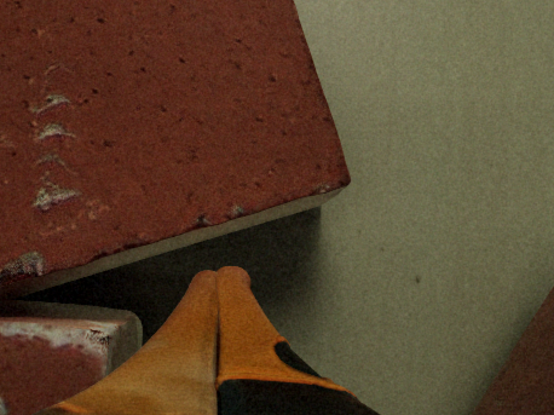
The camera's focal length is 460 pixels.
How close are the fingertips to the spot at column 445, row 370, distance-wise? Report lengths in cm. A rough figure will do. Write numbers in words.

Nine centimetres.

Sighting down the gripper, is the spot at column 123, row 105 within 4 centimetres of that line?

No.

Teleop check — nudging the hand 4 centimetres forward, would it still be short of the spot at column 123, row 105?

No.

